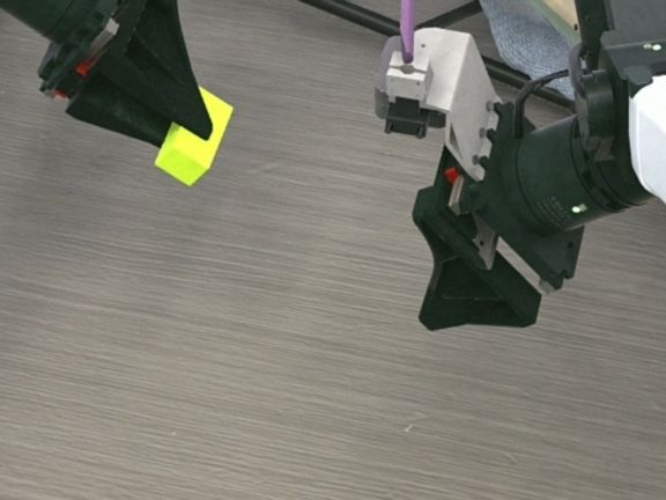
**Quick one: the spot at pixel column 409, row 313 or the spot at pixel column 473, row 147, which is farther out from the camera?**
The spot at pixel column 409, row 313.

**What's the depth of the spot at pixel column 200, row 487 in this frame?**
1.77 m.

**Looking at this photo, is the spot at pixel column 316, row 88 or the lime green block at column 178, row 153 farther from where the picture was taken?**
The spot at pixel column 316, row 88.

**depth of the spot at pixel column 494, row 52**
2.03 m.

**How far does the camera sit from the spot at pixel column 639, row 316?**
1.85 m.

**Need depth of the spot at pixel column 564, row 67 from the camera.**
1.96 m.

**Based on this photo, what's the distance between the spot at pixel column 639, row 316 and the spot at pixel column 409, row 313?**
0.15 m.

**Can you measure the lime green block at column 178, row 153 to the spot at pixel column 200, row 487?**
0.21 m.

